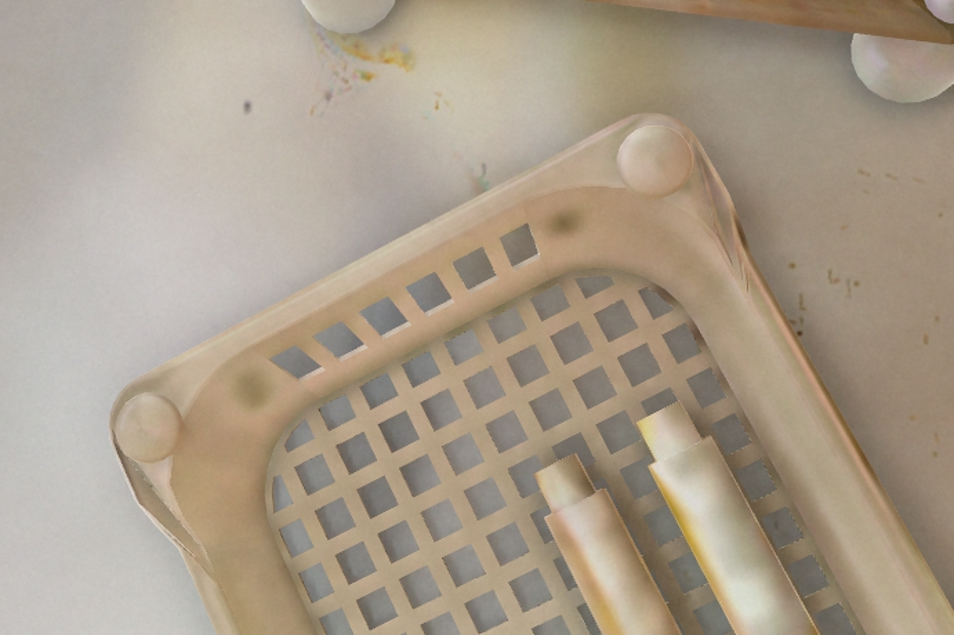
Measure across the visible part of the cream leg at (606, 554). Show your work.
True size ≈ 1.9 cm
Endpoints: (571, 572), (633, 541)
Size in pixels = √((633 - 571)² + (572 - 541)²) = 69 px
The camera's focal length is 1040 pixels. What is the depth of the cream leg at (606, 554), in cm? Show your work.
Depth = focal length × true size / size in pixels = 1040 × 1.9 / 69 = 28.6 cm
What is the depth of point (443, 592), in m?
0.30
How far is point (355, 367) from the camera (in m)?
0.31
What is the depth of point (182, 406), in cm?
28.2
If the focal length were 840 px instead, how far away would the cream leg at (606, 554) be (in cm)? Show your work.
Depth = focal length × true size / size in pixels = 840 × 1.9 / 69 = 23.1 cm
